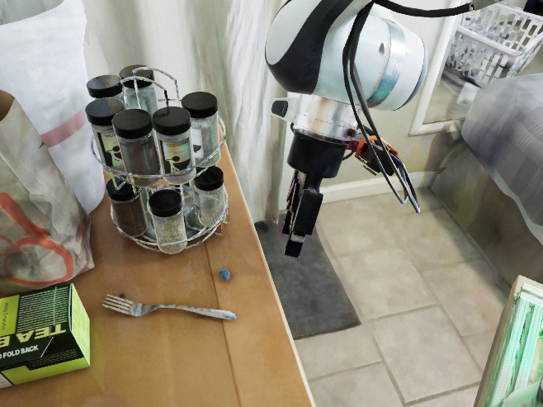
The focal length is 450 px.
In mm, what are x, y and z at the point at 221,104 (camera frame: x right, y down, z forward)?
(-157, -312, 1428)

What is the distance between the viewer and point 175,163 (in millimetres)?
556

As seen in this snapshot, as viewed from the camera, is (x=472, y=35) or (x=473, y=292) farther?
(x=472, y=35)

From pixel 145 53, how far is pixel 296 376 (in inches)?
38.08

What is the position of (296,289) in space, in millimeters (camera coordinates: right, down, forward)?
(97, 330, 1718)

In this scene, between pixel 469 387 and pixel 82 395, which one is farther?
pixel 469 387

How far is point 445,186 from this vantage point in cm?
207.1

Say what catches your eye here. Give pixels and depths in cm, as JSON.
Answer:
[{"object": "metal spice rack", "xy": [150, 234], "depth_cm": 70.2}, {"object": "oregano jar", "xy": [178, 158], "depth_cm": 55.3}, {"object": "spice jar", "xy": [166, 214], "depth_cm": 60.7}, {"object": "laundry basket", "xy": [483, 54], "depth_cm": 206.6}]

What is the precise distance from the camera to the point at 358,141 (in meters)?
0.62

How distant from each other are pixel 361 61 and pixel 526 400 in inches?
17.56

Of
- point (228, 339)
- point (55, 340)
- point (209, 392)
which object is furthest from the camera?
point (228, 339)

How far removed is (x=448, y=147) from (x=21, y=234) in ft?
6.32

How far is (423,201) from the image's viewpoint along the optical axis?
83.43 inches

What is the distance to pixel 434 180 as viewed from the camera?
7.182 feet

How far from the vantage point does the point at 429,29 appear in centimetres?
163.5

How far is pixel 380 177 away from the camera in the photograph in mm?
2097

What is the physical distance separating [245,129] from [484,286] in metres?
1.12

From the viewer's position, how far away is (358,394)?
4.695 feet
